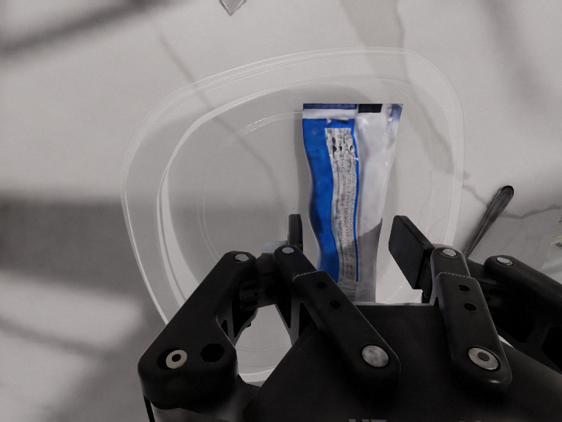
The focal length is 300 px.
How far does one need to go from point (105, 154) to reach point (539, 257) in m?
0.395

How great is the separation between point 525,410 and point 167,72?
17.0cm

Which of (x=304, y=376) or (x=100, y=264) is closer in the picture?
(x=304, y=376)

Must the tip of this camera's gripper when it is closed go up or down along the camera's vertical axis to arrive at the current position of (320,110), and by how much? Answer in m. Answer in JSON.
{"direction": "up", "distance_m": 0.063}

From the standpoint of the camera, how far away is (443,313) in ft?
0.283

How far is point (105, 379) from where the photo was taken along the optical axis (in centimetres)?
19.6

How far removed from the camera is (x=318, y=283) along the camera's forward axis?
9.4 cm

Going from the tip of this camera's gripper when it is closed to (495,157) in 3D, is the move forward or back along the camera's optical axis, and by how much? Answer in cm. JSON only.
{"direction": "forward", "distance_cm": 6.2}

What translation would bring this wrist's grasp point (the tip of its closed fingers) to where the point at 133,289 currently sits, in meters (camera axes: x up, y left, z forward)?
(-0.037, 0.124, 0.009)

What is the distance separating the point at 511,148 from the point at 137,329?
301 mm

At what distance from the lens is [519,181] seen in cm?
25.1

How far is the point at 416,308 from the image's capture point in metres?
0.094

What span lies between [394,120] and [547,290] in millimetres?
100

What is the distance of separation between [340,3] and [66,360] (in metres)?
0.257

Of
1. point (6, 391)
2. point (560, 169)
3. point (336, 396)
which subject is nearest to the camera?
point (336, 396)

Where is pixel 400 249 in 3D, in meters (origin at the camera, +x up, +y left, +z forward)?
(-0.020, -0.061, 0.152)

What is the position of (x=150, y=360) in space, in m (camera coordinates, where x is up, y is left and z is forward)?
(-0.036, 0.032, 0.073)

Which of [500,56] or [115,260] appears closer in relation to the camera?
[115,260]

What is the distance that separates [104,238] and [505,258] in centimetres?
18.9

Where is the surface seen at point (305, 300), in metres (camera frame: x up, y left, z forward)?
(-0.027, -0.007, 0.091)

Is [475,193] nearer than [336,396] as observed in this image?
No

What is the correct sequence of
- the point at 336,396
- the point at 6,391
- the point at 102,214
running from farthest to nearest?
the point at 6,391 > the point at 102,214 > the point at 336,396

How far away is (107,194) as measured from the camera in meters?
0.153

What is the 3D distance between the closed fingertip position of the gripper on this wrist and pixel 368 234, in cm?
1.5

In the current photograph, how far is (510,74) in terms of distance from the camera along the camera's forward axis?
20.5cm

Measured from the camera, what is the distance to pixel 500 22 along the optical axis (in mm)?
187

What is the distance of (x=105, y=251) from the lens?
0.538ft
